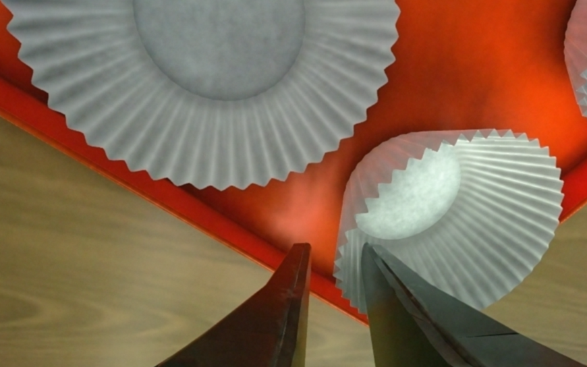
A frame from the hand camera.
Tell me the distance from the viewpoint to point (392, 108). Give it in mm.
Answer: 118 millimeters.
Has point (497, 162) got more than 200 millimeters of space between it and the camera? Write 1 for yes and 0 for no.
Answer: 0
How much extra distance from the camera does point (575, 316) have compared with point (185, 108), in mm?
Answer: 92 millimeters.
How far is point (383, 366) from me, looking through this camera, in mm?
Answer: 87 millimeters.
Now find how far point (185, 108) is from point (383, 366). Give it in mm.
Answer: 86 millimeters.
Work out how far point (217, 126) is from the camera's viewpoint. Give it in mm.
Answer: 101 millimeters.
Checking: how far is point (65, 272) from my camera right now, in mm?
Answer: 133 millimeters.
